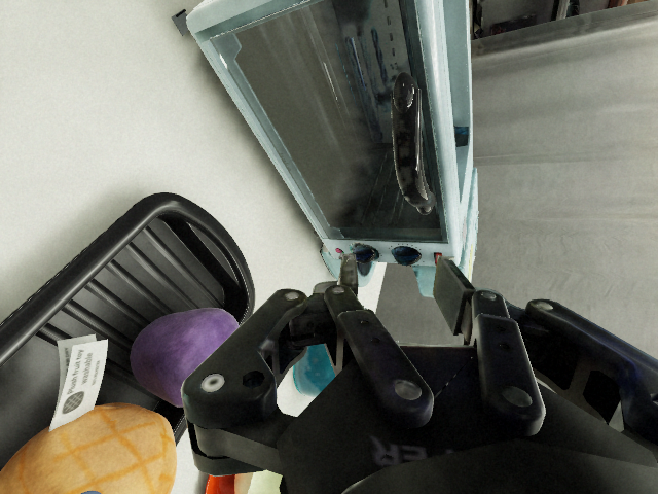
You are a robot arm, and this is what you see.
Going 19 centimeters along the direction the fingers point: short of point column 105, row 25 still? no
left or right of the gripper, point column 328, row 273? left
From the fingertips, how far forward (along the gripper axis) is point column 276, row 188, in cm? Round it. 22 centimeters
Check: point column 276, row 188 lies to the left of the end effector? yes
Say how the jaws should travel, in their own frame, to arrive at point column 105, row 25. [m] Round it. 0.19 meters to the left / 0.14 meters up / 0.08 meters forward
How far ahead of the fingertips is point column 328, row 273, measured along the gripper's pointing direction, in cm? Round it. 30 centimeters
